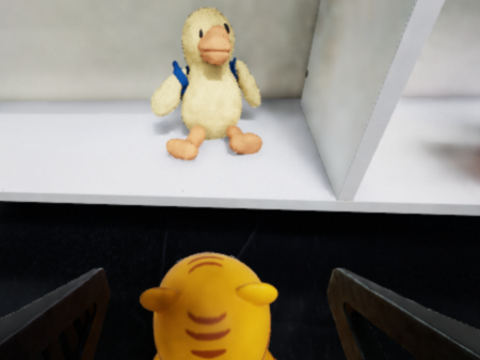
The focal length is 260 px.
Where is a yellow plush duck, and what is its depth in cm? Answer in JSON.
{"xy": [204, 47], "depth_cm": 21.1}
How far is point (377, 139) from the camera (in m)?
0.166
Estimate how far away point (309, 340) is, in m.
0.219
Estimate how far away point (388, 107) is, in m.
0.152
